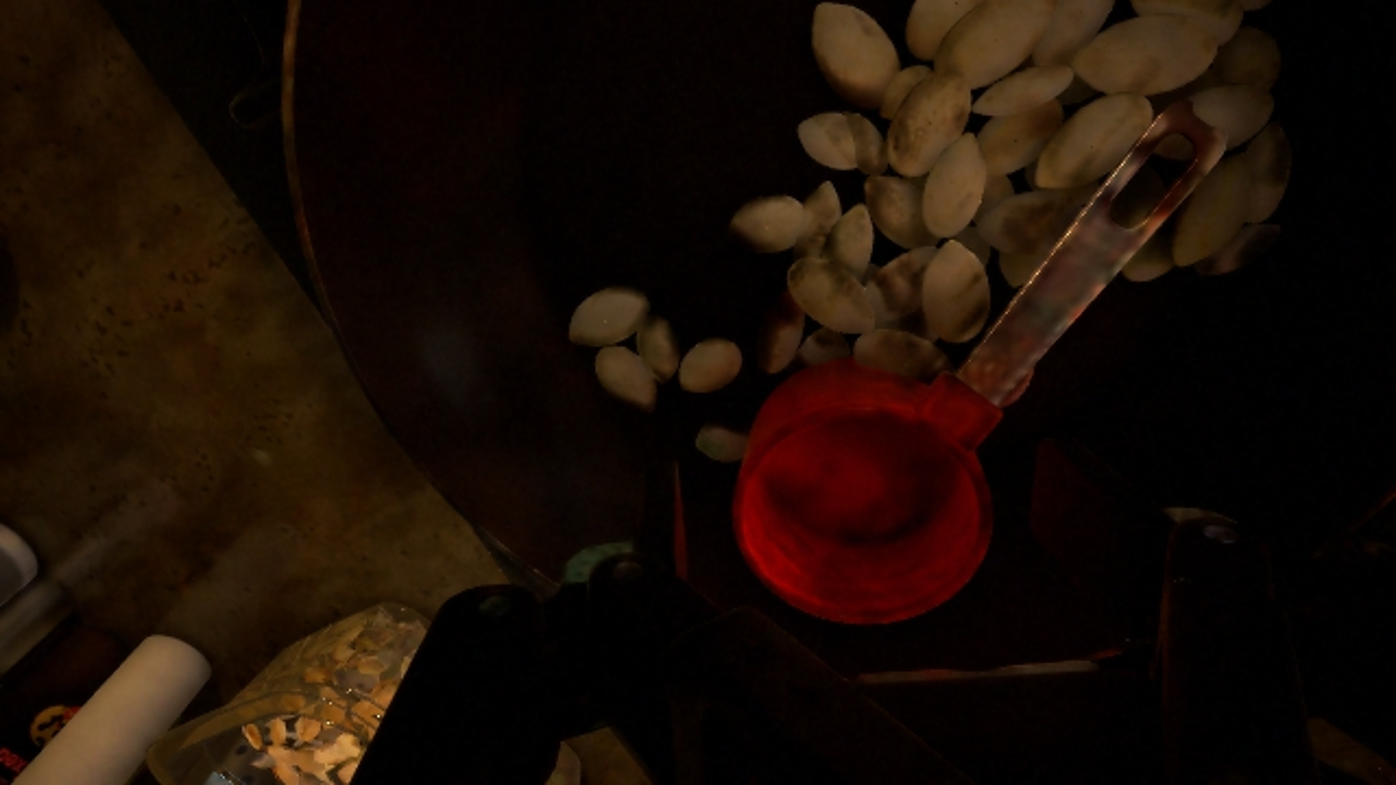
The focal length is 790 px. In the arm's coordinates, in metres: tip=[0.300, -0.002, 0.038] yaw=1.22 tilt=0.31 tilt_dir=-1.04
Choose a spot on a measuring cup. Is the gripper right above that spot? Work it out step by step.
Measuring cup: pixel (860, 476)
Going straight down, the gripper lands at: (849, 421)
Error right in the image ≈ 0.003 m
Error up in the image ≈ -0.014 m
Image right, in the arm's axes = (cos(yaw), sin(yaw)) = (cos(1.22), sin(1.22)) = (0.344, 0.939)
Image up, in the arm's axes = (-sin(yaw), cos(yaw)) = (-0.939, 0.344)
Move = error right * image right + error up * image up = 0.003 * (0.344, 0.939) + (-0.014) * (-0.939, 0.344) = (0.014, -0.002) m
Target = tip + move = (0.300, -0.002) + (0.014, -0.002) = (0.314, -0.004) m
Length of the move = sqrt(0.014^2 + (-0.002)^2) = 0.014 m
Lined up (within 0.02 m)? 0.014 < 0.02, so yes
